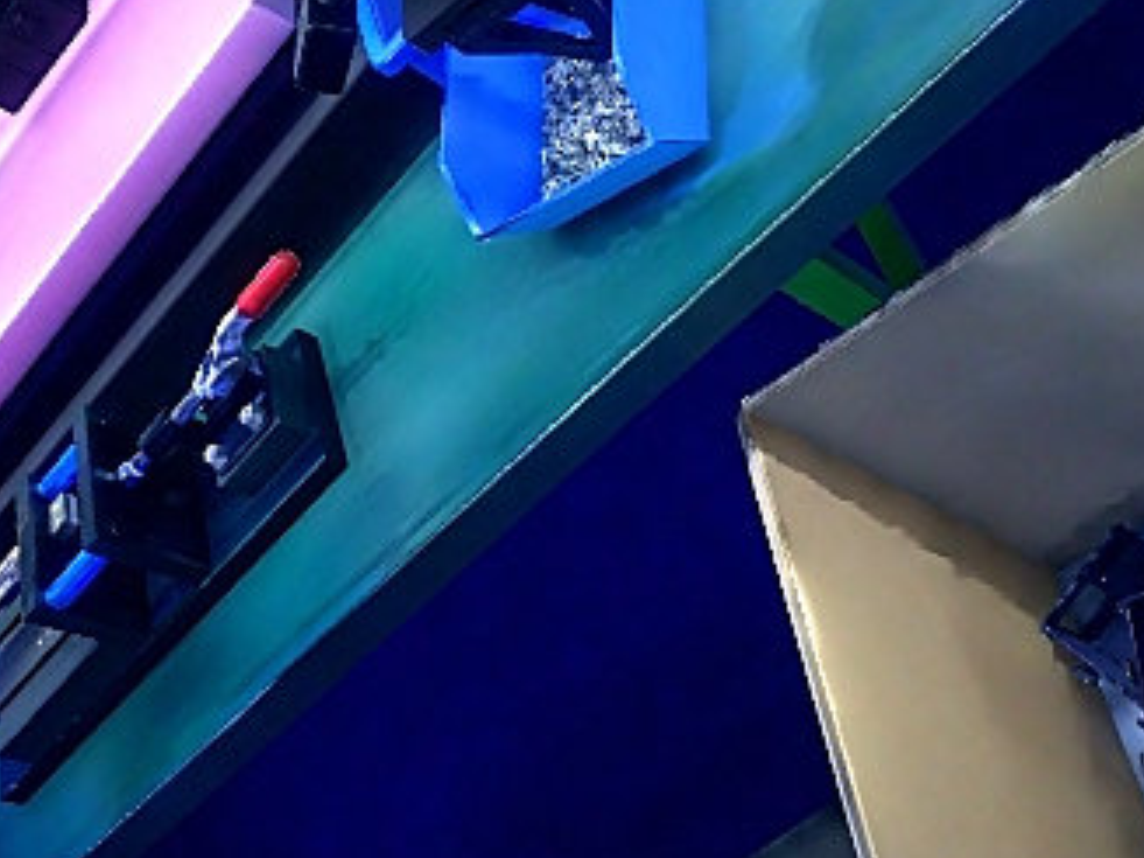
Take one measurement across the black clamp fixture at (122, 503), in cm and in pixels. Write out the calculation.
Actual size ~ 11.9 cm
Edges: (68, 451), (220, 598)
Apparent size = sqrt((220 - 68)**2 + (598 - 451)**2) = 211 px
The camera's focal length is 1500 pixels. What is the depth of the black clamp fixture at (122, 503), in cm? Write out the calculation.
Depth = focal length * actual size / apparent size = 1500 * 11.9 / 211 = 84.6 cm
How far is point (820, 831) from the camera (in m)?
1.22
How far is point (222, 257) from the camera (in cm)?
87.5
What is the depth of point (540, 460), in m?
0.72
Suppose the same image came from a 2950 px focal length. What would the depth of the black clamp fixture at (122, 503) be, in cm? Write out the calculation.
Depth = focal length * actual size / apparent size = 2950 * 11.9 / 211 = 166.4 cm
